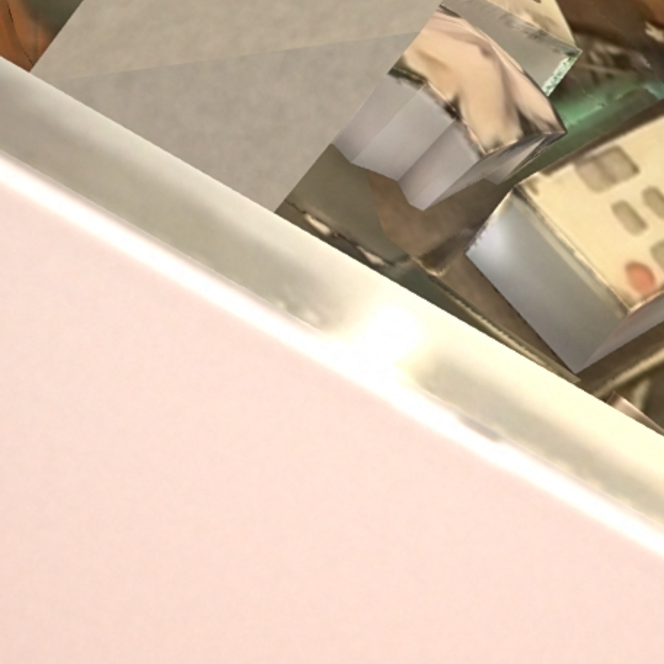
Q1. For the spot at (143, 76) and the remote control seen at (629, 216), which is farther from the camera?
A1. The remote control seen at (629, 216)

Q2. What's the camera depth reading for the spot at (188, 15), in cm? A rough figure will do. Spell it out.
A2. Thirty-nine centimetres

Q3. If I'm looking through this camera, how far away is the spot at (246, 111), in cm? A rough figure will do. Spell it out.
A3. Thirty-nine centimetres

Q4. I want to know how far the spot at (606, 229) is from the camera. In cm, please. A rough figure will do. Spell it out.
A4. Fifty-seven centimetres

Q5. Which is farther away in this picture, the spot at (522, 275) or the spot at (171, 111)?
A5. The spot at (522, 275)

Q6. distance camera the spot at (396, 15)
In cm, please. A rough figure will do. Spell it out.
A6. Thirty-nine centimetres

